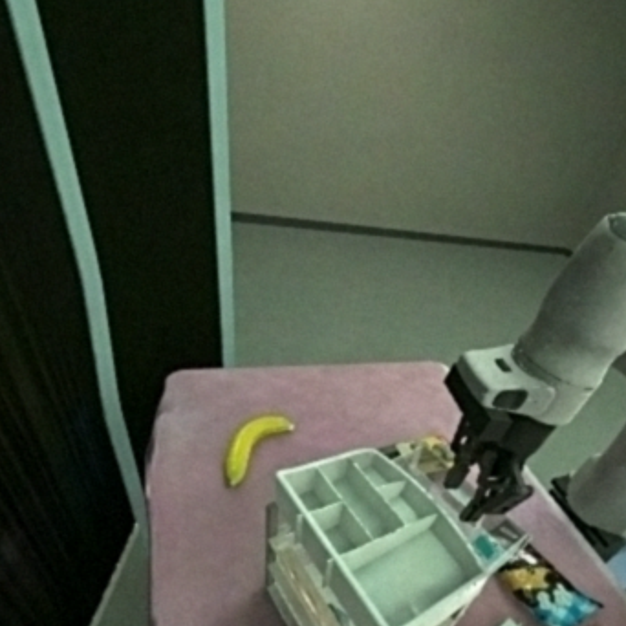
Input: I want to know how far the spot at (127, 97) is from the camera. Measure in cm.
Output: Depth: 96.0 cm.
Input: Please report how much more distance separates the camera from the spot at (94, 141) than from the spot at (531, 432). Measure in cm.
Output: It's 54.4 cm deeper.
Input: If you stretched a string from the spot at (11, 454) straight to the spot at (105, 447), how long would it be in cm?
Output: Close to 32.0 cm.
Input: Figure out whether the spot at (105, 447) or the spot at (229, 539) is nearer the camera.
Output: Closer: the spot at (229, 539)
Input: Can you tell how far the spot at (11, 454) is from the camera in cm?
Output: Somewhere near 71.5 cm.
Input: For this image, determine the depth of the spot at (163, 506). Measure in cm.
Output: Roughly 65.0 cm.
